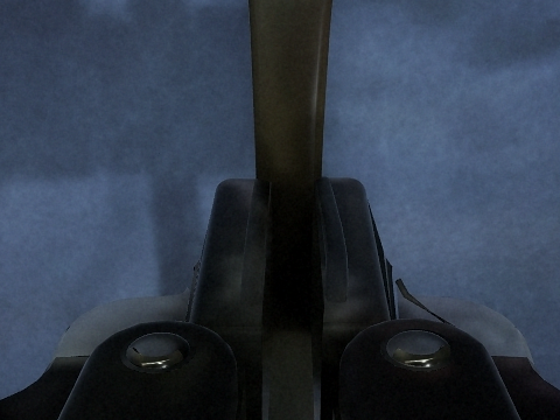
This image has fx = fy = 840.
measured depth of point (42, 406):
6.8 centimeters
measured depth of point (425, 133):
15.3 centimeters
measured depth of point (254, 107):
10.1 centimeters
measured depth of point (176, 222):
16.1 centimeters
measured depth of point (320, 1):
9.7 centimeters
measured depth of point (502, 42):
14.6 centimeters
